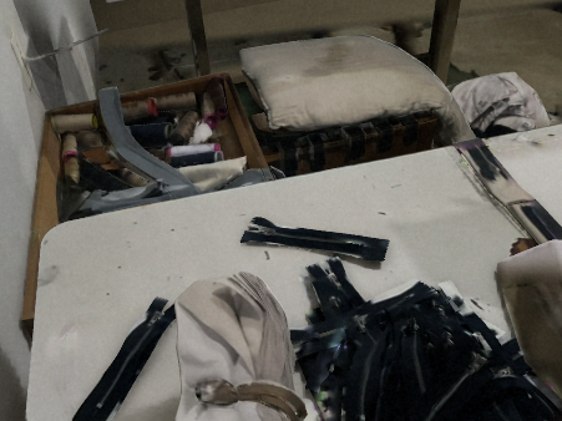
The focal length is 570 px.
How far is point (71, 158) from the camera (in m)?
1.265
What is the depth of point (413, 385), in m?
0.467
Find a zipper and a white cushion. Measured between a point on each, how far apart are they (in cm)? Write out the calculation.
Zipper: at (141, 345), depth: about 55.0 cm
White cushion: at (363, 74), depth: about 125.5 cm
Difference in the image plane: about 60.6 cm
Depth difference = 125.5 - 55.0 = 70.5 cm
Distance = sqrt(difference in the image plane^2 + depth difference^2) = sqrt(60.6^2 + 70.5^2) = 93.0 cm
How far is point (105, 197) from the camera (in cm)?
114.6
